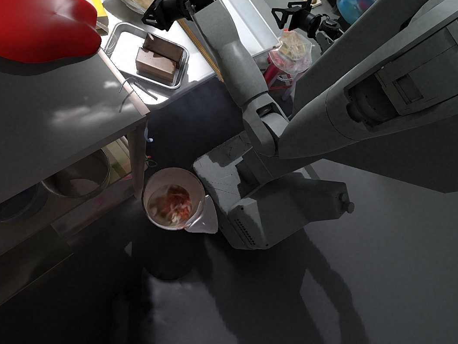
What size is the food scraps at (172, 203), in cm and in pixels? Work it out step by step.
Physical size: about 19.4 cm
Edges: (156, 220), (186, 190)
Size in pixels = sqrt((186 - 156)^2 + (220 - 190)^2) = 42 px
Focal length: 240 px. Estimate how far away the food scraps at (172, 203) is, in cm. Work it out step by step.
Depth = focal length * physical size / size in pixels = 240 * 19.4 / 42 = 110.9 cm
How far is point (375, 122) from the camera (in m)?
0.373
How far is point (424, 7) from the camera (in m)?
0.344
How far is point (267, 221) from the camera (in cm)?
98.3
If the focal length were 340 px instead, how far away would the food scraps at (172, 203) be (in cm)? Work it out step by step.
Depth = focal length * physical size / size in pixels = 340 * 19.4 / 42 = 157.0 cm
